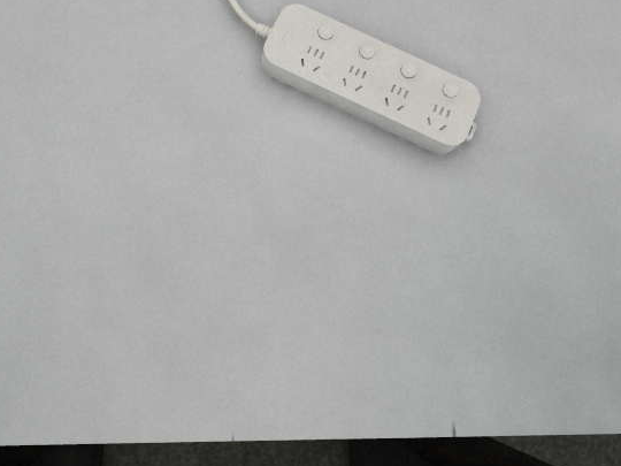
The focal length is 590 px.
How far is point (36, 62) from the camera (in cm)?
54.7
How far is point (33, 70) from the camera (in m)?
0.544
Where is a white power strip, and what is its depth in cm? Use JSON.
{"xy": [408, 99], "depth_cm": 53.6}
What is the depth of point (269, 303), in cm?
50.8
